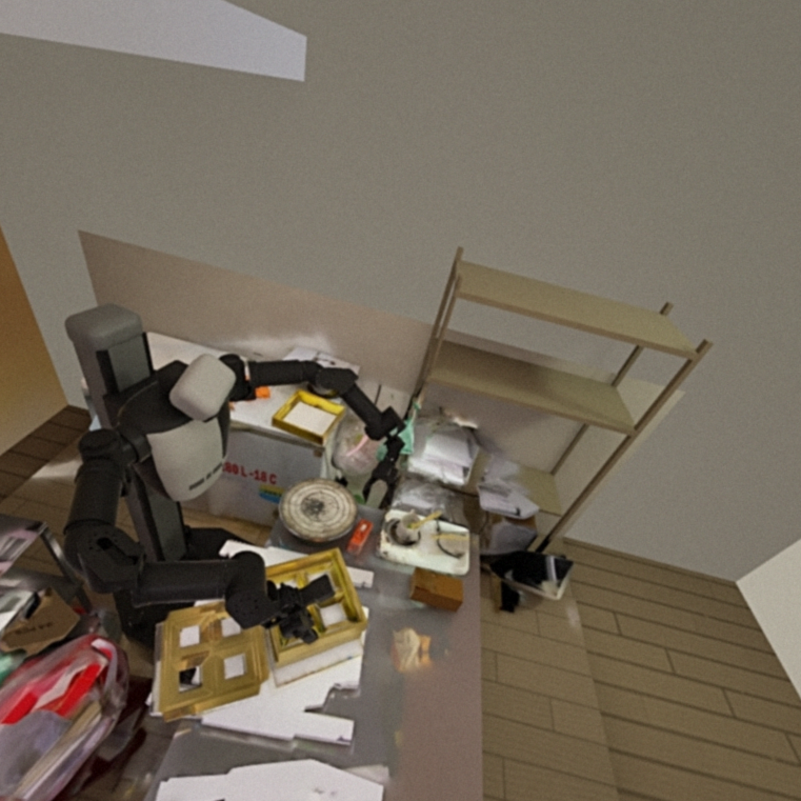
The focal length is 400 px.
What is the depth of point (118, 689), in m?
1.248
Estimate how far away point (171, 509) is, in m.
1.536
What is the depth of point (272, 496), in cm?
217.5
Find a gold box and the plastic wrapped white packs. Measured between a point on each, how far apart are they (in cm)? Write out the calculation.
Gold box: at (311, 416), depth ≈ 199.8 cm
Plastic wrapped white packs: at (446, 447), depth ≈ 214.7 cm
Difference across the image ≈ 71.4 cm
Depth difference = 214.7 − 199.8 = 14.9 cm
Straight-line distance = √(difference across the image² + depth difference²) = √(71.4² + 14.9²) = 72.9 cm
